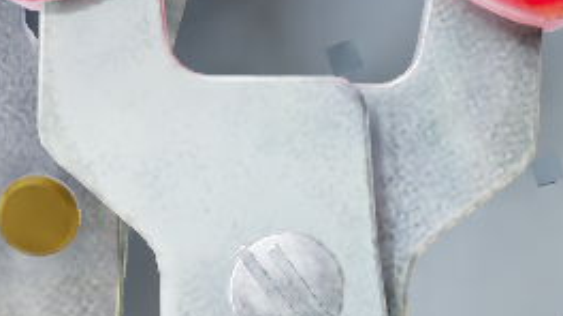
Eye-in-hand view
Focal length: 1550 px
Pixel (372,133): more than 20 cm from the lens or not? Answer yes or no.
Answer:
No.
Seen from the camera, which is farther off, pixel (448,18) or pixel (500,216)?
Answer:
Pixel (500,216).
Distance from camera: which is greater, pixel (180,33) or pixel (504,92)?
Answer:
Pixel (180,33).
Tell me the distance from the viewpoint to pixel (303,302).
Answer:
9.0 cm.
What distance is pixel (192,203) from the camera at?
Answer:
9.1 cm.
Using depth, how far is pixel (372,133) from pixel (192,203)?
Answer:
1.2 cm.
